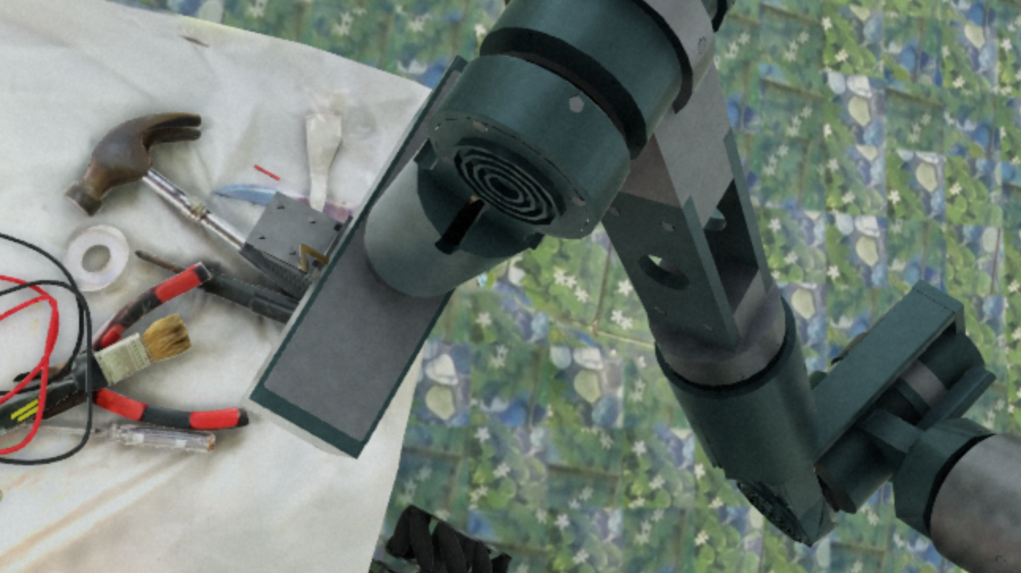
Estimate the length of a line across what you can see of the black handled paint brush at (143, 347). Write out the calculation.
Physical size ≈ 7.1 cm
Opposite edges: (91, 371), (186, 329)
Size in pixels = √((186 - 91)² + (371 - 329)²) = 104 px
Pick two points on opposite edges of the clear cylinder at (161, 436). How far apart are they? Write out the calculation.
Physical size ≈ 8.4 cm
Opposite edges: (91, 430), (213, 442)
Size in pixels = √((213 - 91)² + (442 - 430)²) = 123 px
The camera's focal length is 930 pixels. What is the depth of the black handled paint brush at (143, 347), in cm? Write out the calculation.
Distance = focal length × physical size / size in pixels = 930 × 7.1 / 104 = 63.5 cm
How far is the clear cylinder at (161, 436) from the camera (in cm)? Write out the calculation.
Distance = focal length × physical size / size in pixels = 930 × 8.4 / 123 = 63.5 cm
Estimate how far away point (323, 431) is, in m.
0.328
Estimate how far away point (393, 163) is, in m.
0.342
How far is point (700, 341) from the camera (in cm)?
33.1
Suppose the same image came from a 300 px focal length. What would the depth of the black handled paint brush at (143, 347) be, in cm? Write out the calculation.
Distance = focal length × physical size / size in pixels = 300 × 7.1 / 104 = 20.5 cm
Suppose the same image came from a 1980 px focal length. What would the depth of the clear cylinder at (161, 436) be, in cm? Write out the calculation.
Distance = focal length × physical size / size in pixels = 1980 × 8.4 / 123 = 135.2 cm
